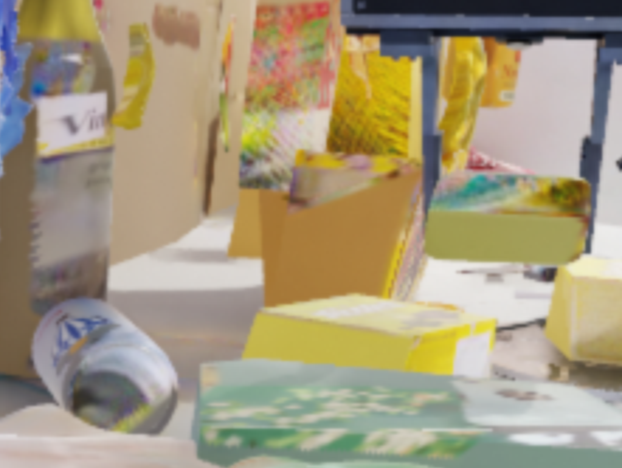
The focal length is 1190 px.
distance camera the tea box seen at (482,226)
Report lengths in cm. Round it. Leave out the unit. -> 53
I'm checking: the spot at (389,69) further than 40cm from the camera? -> yep
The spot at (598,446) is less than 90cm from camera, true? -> yep
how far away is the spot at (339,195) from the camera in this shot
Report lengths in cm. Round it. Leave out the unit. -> 82
